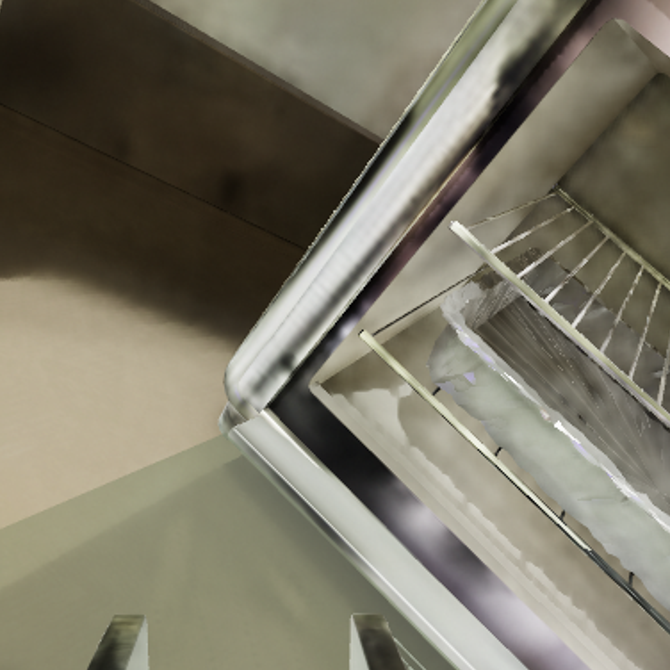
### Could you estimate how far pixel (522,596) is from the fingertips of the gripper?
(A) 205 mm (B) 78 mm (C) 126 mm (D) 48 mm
(A)

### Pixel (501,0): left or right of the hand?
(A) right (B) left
(A)

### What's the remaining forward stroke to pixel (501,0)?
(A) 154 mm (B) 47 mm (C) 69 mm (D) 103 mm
(D)

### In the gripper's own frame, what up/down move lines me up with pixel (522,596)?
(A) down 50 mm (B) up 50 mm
(A)

